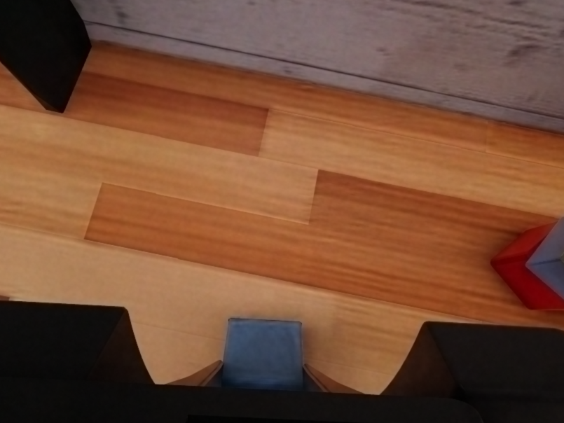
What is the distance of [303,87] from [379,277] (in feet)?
0.35

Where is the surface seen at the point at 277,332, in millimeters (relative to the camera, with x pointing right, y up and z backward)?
(-2, -47, -161)

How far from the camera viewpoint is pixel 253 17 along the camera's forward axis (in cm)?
17.9

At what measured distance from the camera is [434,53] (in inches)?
7.06

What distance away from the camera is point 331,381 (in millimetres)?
119

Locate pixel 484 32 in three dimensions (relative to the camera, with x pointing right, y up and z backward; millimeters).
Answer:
(80, 71, -162)

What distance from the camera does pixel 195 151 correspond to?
0.684ft

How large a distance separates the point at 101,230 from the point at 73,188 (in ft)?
0.08

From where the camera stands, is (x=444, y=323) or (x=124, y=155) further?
(x=124, y=155)

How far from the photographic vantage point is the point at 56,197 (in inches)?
7.83

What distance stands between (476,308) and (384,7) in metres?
0.14

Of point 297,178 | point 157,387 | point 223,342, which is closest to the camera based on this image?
point 157,387

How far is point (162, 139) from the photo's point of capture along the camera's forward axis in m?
0.21

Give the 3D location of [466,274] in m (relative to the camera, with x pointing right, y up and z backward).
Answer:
(0.090, -0.030, -0.202)

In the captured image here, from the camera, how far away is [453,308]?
198mm

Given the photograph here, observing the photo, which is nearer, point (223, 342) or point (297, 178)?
point (223, 342)

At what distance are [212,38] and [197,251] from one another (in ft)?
0.34

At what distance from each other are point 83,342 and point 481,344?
1.78 inches

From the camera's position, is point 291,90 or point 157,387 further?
point 291,90

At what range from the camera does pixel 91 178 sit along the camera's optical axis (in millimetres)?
202

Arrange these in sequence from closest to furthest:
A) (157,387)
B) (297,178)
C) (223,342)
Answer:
(157,387)
(223,342)
(297,178)

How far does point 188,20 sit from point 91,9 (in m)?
0.05

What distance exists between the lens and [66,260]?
0.19m
